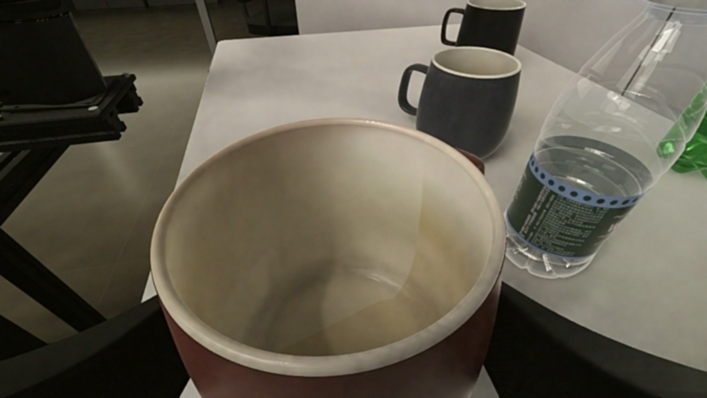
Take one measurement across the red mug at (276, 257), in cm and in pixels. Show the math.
Real size ≈ 6.8 cm
Endpoints: (149, 257), (504, 257)
Size in pixels = 504 − 149 = 355 px
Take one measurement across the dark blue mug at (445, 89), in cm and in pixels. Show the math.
Real size ≈ 12.1 cm
Endpoints: (402, 75), (513, 112)
Size in pixels = √((513 − 402)² + (112 − 75)²) = 117 px
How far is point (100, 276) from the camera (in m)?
1.102
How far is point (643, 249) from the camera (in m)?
0.233
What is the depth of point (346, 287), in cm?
15.0
